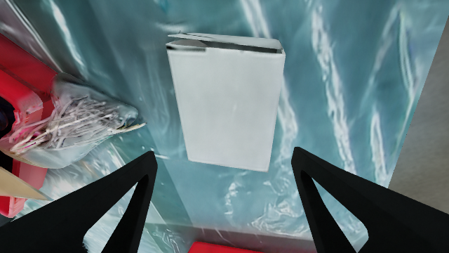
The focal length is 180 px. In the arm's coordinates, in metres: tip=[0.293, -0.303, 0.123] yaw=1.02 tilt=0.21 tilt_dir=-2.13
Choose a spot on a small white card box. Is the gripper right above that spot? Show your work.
Small white card box: at (240, 102)
Where the gripper would land: (233, 122)
Offset right in the image ~ 0.006 m
Offset up in the image ~ 0.019 m
Image right, in the arm's axes = (cos(yaw), sin(yaw)) = (cos(1.02), sin(1.02)) = (0.523, 0.852)
Image up, in the arm's axes = (-sin(yaw), cos(yaw)) = (-0.852, 0.523)
Move = offset right * image right + offset up * image up = 0.006 * (0.523, 0.852) + 0.019 * (-0.852, 0.523) = (-0.013, 0.015) m
Target = tip + move = (0.293, -0.303) + (-0.013, 0.015) = (0.280, -0.288) m
Distance to move = sqrt((-0.013)**2 + 0.015**2) = 0.01985 m
Lined up (within 0.02 m)? 0.01985 < 0.02, so yes
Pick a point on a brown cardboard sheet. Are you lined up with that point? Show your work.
Brown cardboard sheet: at (17, 190)
Where the gripper would land: (233, 122)
Offset right in the image ~ -0.297 m
Offset up in the image ~ -0.124 m
Image right, in the arm's axes = (cos(yaw), sin(yaw)) = (cos(1.02), sin(1.02)) = (0.523, 0.852)
Image up, in the arm's axes = (-sin(yaw), cos(yaw)) = (-0.852, 0.523)
Move = offset right * image right + offset up * image up = -0.297 * (0.523, 0.852) + (-0.124) * (-0.852, 0.523) = (-0.050, -0.318) m
Target = tip + move = (0.293, -0.303) + (-0.050, -0.318) = (0.243, -0.621) m
Distance to move = sqrt((-0.050)**2 + (-0.318)**2) = 0.322 m
Lined up (within 0.02 m)? 0.322 >= 0.02, so no
